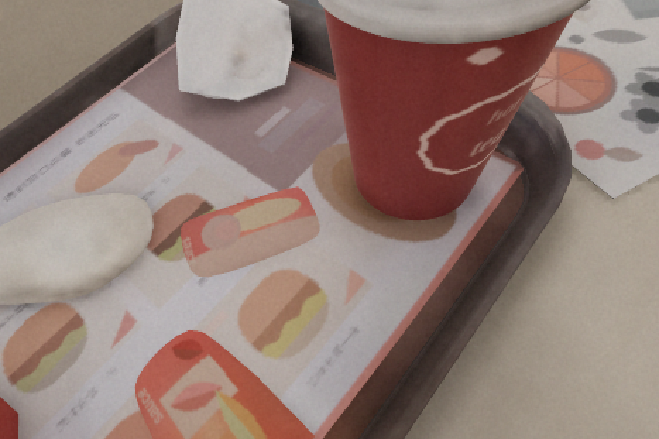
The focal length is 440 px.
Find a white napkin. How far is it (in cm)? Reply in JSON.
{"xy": [240, 52], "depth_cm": 28.6}
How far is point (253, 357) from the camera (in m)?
0.20
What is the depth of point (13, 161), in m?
0.30
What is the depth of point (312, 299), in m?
0.21
